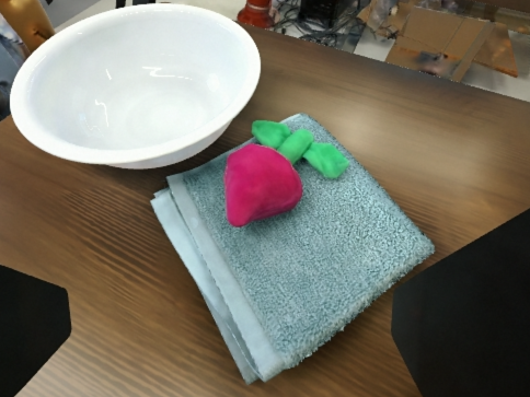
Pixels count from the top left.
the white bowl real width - 8.0 inches
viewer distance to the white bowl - 13.3 inches
